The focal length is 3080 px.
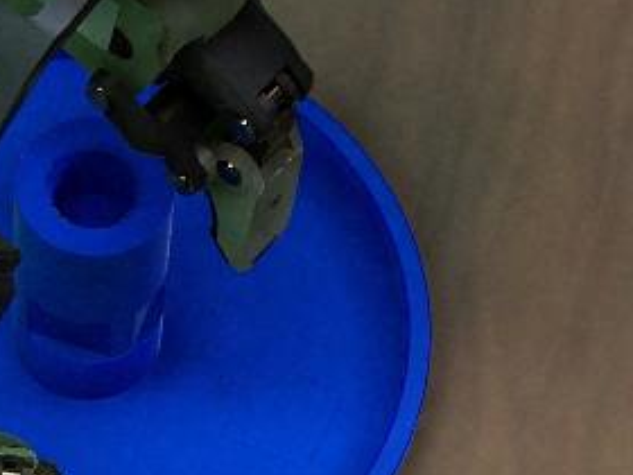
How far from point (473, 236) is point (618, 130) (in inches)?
2.43

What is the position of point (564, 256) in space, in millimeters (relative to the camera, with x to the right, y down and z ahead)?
(76, 6, 943)

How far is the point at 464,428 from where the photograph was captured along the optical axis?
0.91 metres

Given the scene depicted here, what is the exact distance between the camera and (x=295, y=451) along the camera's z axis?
897 millimetres

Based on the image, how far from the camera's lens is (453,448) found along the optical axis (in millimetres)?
909

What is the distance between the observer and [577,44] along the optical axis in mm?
979

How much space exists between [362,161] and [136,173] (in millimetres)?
115

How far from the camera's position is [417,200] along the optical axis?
947 millimetres

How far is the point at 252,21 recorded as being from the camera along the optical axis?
0.72 meters

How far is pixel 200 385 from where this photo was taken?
0.91 metres

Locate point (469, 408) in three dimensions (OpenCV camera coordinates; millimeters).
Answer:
(45, 51, 916)

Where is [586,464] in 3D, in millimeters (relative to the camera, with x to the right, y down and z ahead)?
(80, 67, 911)

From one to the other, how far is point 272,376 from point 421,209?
7.7 cm

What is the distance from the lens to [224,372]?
0.91 meters

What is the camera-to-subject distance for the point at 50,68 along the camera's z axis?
95.0 cm
